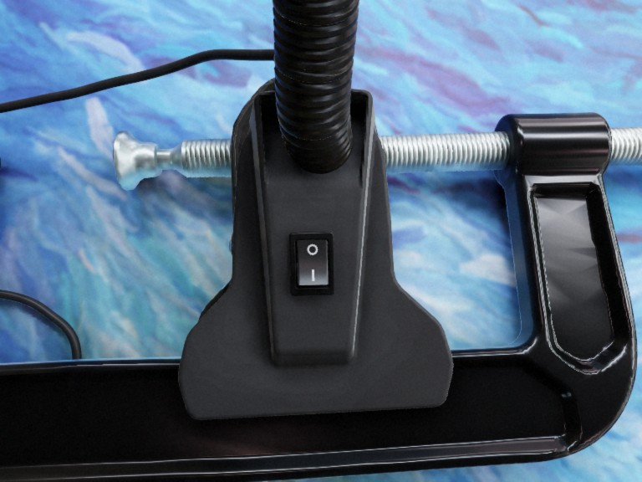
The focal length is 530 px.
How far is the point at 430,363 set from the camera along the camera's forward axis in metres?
0.183

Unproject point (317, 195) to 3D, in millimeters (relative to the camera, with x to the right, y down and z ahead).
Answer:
(-1, -14, 165)

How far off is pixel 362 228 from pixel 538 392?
0.095 m

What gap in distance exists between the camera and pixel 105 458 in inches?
7.36

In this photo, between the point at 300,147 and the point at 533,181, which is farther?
the point at 533,181

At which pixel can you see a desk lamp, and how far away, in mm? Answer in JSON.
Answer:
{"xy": [312, 333], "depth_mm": 172}

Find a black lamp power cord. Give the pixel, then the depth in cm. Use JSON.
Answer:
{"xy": [224, 53], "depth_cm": 18.4}

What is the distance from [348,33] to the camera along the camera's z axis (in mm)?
129

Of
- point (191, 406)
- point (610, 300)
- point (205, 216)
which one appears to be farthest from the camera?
point (205, 216)

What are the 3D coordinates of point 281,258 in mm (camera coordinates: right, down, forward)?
(-13, 6, 167)

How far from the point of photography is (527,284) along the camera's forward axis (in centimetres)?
20.5

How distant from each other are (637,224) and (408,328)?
13.0 centimetres

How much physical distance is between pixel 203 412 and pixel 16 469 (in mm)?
70

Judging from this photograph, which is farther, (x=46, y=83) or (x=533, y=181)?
(x=46, y=83)

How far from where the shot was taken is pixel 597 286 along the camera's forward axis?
8.09 inches

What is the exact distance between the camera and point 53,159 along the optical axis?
235 millimetres

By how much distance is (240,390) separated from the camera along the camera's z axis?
18.1 cm

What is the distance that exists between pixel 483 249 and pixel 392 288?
2.82 inches

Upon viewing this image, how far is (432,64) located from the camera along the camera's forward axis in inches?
9.69
